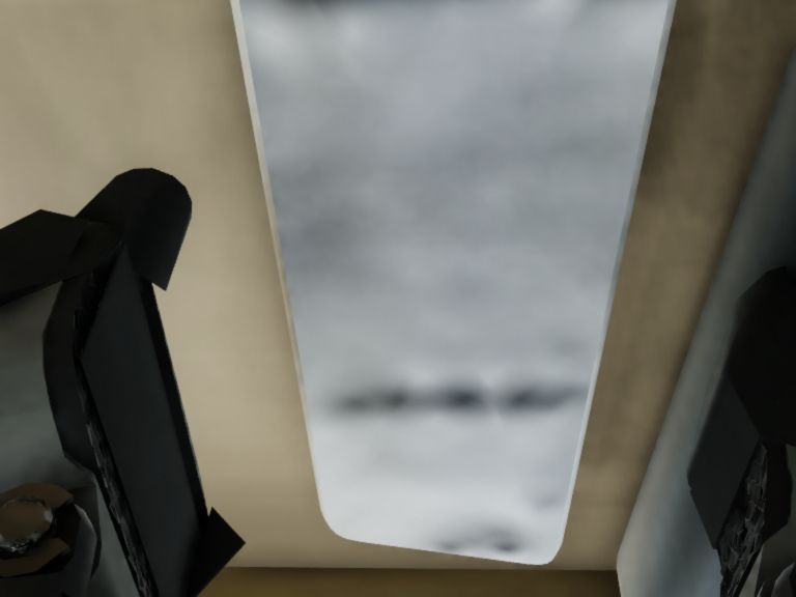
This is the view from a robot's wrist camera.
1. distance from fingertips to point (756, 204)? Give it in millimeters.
roughly 45 mm
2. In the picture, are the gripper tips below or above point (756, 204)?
below
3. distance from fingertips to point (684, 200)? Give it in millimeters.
roughly 41 mm
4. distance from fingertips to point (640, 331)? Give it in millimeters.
roughly 48 mm
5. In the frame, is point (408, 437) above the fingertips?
no
